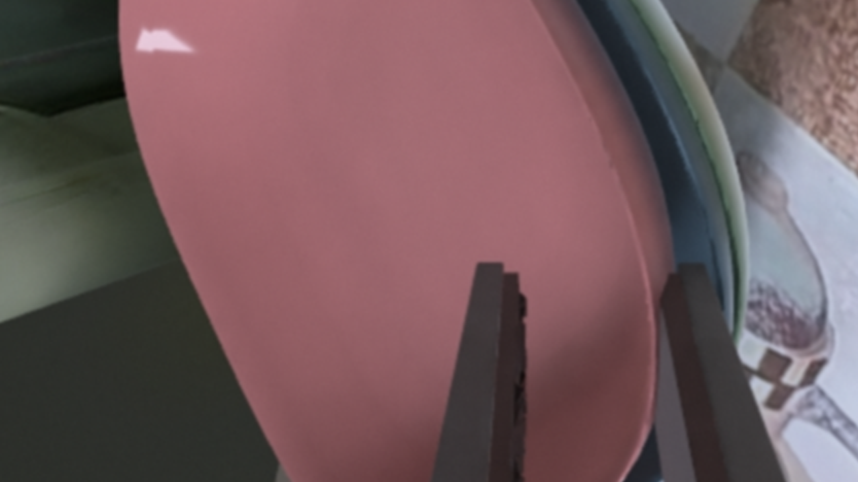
The green square bowl seen at (699, 107) is at a depth of 0.143 m.
The lateral shift required before the jaws line up with the green square bowl seen at (699, 107) is 0.014 m to the right.
According to the wrist camera, the green square bowl seen at (699, 107) sits relative to the claw's center line at 0.028 m up.
